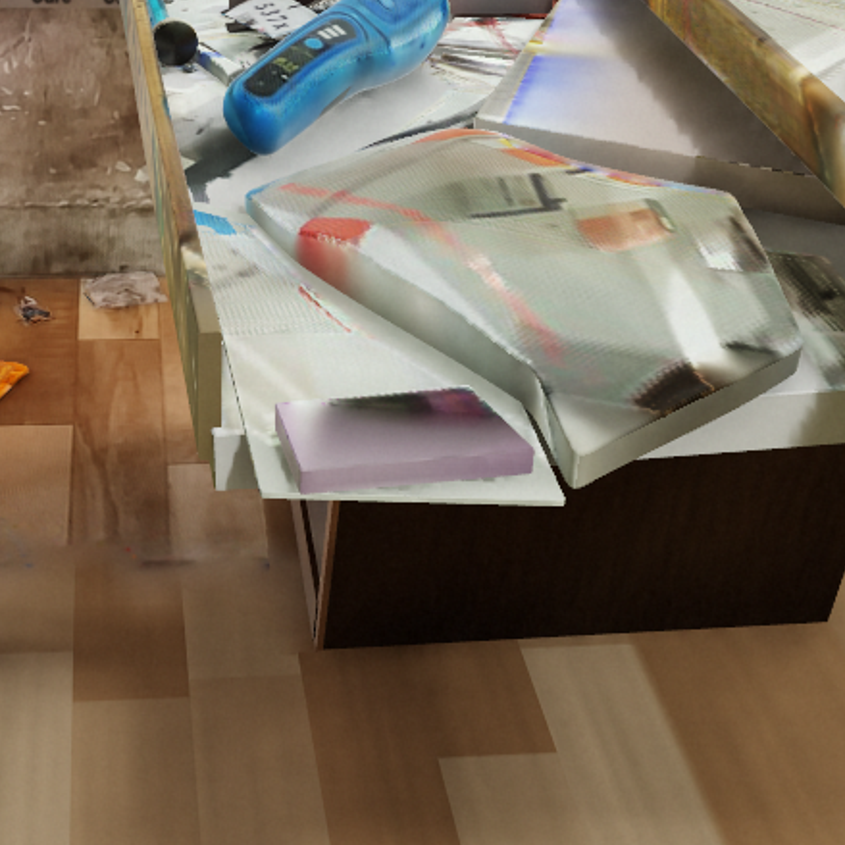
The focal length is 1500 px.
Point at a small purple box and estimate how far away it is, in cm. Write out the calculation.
Pixel: (418, 451)
Opposite edges: (283, 448), (513, 428)
Size in the image = √((513 − 283)² + (448 − 428)²) = 231 px
Actual size ≈ 5.1 cm
Depth = focal length × actual size ÷ size in the image = 1500 × 5.1 ÷ 231 = 33.1 cm
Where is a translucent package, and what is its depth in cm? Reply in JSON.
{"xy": [459, 260], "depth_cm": 37.8}
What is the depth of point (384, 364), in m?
0.367
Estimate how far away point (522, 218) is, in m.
0.402
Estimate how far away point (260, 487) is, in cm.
32.4
